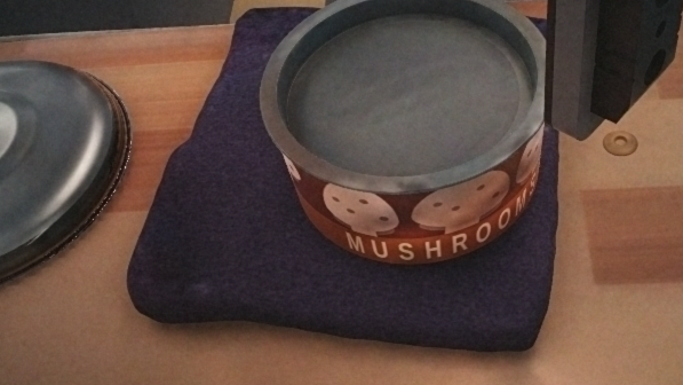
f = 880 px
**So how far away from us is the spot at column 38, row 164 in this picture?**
24.2 cm

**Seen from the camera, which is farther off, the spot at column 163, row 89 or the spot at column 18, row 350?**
The spot at column 163, row 89

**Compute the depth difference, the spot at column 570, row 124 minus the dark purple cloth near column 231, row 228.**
-6.9 cm

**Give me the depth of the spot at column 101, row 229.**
23.9 cm

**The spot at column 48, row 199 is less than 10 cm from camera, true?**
No

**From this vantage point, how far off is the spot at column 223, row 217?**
22.0 cm

